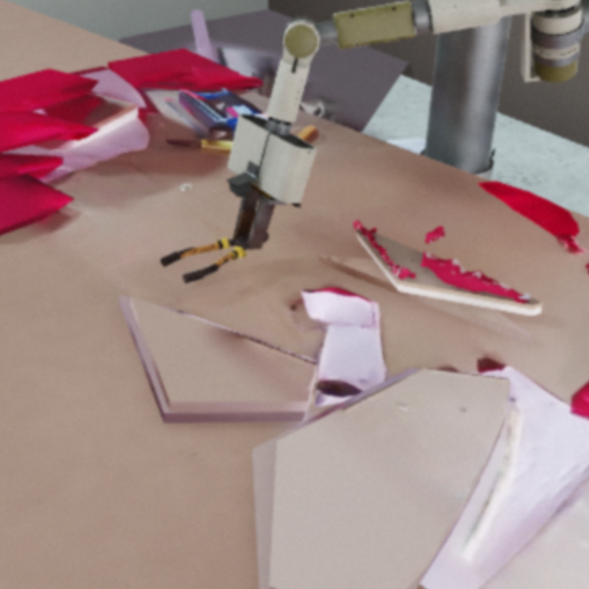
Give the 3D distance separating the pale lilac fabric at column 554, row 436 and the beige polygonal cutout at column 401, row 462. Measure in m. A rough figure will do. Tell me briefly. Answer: Somewhere around 0.2 metres.
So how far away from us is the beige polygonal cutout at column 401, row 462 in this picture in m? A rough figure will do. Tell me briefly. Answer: Depth: 1.0 metres.
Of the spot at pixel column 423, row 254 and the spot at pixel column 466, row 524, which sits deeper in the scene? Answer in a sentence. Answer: The spot at pixel column 423, row 254, it's more distant.
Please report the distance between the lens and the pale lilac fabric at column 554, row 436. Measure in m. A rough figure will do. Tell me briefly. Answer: About 1.1 metres from the camera.
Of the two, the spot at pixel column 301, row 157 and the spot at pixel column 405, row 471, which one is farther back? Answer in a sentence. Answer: I think the spot at pixel column 301, row 157.
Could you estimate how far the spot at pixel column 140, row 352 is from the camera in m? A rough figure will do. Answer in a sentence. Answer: I'd estimate 1.2 metres.
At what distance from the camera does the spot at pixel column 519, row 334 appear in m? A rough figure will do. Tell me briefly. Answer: 1.3 metres or so.
